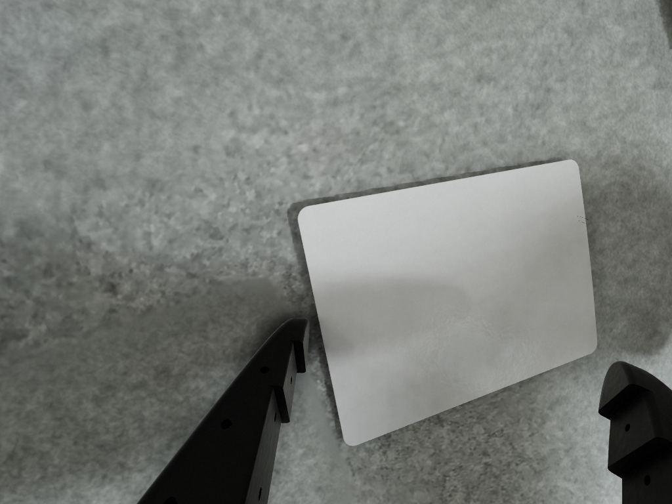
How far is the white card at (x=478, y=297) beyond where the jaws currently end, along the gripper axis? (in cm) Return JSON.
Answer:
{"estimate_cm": 1}
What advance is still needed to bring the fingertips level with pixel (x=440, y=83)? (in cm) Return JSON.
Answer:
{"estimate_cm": 4}
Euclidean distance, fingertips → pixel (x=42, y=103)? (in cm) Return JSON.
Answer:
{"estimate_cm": 8}
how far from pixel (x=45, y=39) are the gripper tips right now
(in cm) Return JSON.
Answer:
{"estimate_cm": 9}
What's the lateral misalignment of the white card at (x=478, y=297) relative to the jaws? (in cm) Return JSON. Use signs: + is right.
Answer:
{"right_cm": 3}
